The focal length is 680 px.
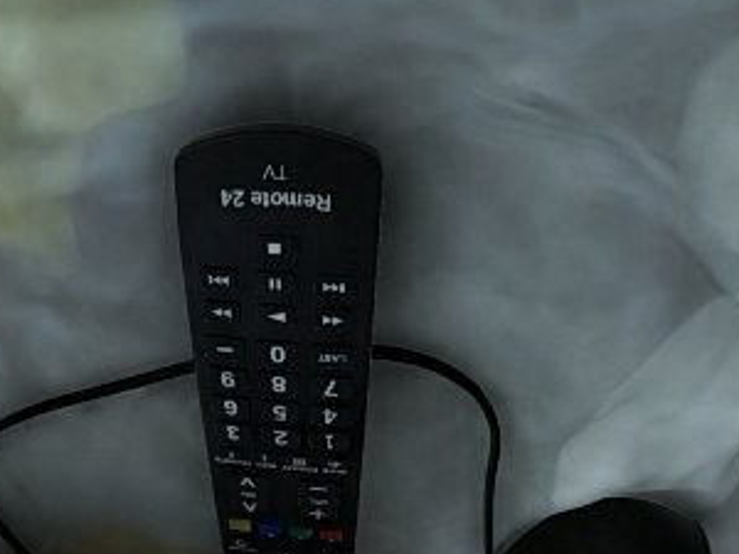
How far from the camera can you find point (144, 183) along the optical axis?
177 mm

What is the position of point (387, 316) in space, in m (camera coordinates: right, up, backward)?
(0.005, -0.012, -0.203)

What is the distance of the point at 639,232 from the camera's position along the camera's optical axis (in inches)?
6.89

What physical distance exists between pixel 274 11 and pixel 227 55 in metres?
0.016

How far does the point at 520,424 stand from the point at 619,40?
12.5cm

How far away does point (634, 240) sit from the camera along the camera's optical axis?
175mm

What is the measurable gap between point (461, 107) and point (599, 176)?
0.040 metres

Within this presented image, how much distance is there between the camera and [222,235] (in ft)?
0.533

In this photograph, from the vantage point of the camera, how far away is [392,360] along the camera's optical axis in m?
0.205

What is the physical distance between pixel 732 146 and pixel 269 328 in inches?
5.44

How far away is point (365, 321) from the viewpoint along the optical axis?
0.174 metres

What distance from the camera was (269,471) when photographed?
20.6cm

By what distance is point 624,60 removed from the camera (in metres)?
0.158

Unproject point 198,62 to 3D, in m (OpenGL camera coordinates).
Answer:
(-0.040, 0.053, -0.157)

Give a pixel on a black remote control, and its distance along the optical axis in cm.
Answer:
[306, 323], 17.5 cm
